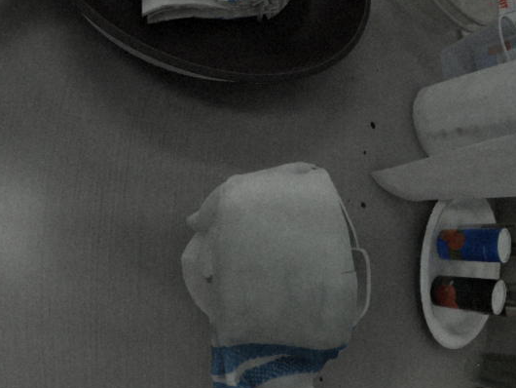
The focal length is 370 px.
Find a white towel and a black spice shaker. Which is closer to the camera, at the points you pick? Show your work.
White towel: at (260, 244), depth ~ 11.9 cm
Black spice shaker: at (460, 291), depth ~ 39.6 cm
Depths: 11.9 < 39.6
Answer: white towel
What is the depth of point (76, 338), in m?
0.225
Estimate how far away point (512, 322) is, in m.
0.500
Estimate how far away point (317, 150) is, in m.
0.342
